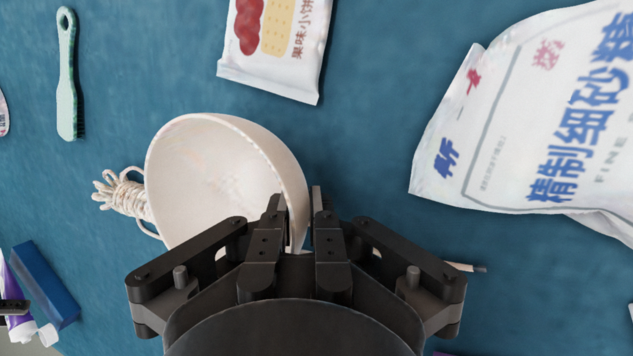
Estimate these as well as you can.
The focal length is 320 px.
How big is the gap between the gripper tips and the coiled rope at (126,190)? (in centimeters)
About 24.3 cm from the coiled rope at (126,190).

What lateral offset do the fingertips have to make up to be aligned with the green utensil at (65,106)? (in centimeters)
It comes to 29.4 cm left.

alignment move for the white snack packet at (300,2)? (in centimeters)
The offset is 0.1 cm left and 12.3 cm up.

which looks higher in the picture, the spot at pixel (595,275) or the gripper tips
In the picture, the gripper tips appear higher than the spot at pixel (595,275).

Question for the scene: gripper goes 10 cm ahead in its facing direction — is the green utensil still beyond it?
yes

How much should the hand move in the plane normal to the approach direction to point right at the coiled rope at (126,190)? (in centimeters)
The alignment correction needed for the coiled rope at (126,190) in gripper coordinates is 19.4 cm left and 5.1 cm down.

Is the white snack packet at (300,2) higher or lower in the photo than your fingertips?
The white snack packet at (300,2) is higher in the photo.

